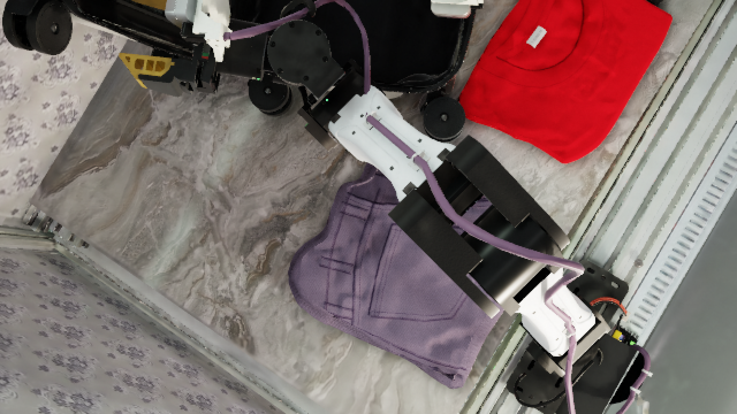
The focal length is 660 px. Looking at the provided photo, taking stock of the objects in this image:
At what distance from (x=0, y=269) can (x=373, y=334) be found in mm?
509

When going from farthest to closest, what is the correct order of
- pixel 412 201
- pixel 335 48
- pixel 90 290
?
1. pixel 90 290
2. pixel 335 48
3. pixel 412 201

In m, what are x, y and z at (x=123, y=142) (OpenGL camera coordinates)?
(-0.375, 0.100, -1.018)

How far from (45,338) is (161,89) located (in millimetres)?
333

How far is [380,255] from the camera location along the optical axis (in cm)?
90.3

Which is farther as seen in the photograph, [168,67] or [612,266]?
[612,266]

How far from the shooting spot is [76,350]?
2.597ft

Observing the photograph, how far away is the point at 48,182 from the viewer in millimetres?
1031

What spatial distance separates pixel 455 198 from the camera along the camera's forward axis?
1.734 ft

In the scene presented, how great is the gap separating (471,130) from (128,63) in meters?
0.469

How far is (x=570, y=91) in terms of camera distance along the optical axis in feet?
2.942

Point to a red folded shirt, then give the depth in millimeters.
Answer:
(568, 60), 903 millimeters

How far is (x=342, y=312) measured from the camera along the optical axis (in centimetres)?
89.5

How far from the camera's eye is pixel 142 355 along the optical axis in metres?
0.888

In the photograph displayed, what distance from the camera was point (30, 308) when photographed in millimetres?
828

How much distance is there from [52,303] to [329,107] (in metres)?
0.491

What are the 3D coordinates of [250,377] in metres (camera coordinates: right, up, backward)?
(-0.178, -0.258, -1.001)

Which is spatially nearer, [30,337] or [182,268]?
[30,337]
